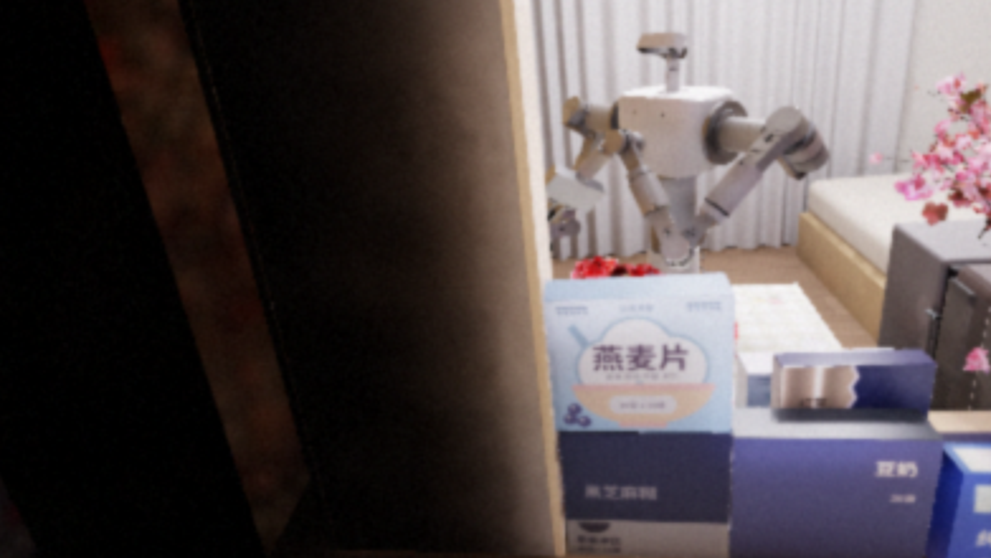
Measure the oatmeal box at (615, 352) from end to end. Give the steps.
Actual size ≈ 26.6 cm
Endpoints: (547, 352), (732, 352)
Apparent size = 732 − 547 = 185 px
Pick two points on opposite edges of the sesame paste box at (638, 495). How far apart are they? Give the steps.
Actual size ≈ 26.4 cm
Endpoints: (562, 495), (729, 495)
Apparent size = 729 − 562 = 167 px
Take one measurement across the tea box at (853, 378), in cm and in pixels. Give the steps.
Actual size ≈ 9.2 cm
Endpoints: (851, 407), (855, 350)
Apparent size = √((855 − 851)² + (407 − 350)²) = 57 px
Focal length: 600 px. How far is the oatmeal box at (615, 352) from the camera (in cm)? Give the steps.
Depth = focal length × actual size ÷ apparent size = 600 × 26.6 ÷ 185 = 86.3 cm
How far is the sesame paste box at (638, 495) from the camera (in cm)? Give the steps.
Depth = focal length × actual size ÷ apparent size = 600 × 26.4 ÷ 167 = 94.9 cm
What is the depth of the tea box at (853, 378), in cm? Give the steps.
Depth = focal length × actual size ÷ apparent size = 600 × 9.2 ÷ 57 = 96.8 cm
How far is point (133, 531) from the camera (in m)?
1.237
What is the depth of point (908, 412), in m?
0.917
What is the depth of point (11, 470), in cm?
123.7
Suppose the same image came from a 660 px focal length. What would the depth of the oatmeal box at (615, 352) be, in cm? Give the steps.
Depth = focal length × actual size ÷ apparent size = 660 × 26.6 ÷ 185 = 94.9 cm
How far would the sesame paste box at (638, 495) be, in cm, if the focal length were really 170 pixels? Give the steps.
Depth = focal length × actual size ÷ apparent size = 170 × 26.4 ÷ 167 = 26.9 cm
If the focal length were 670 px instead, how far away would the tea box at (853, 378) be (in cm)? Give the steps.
Depth = focal length × actual size ÷ apparent size = 670 × 9.2 ÷ 57 = 108.1 cm
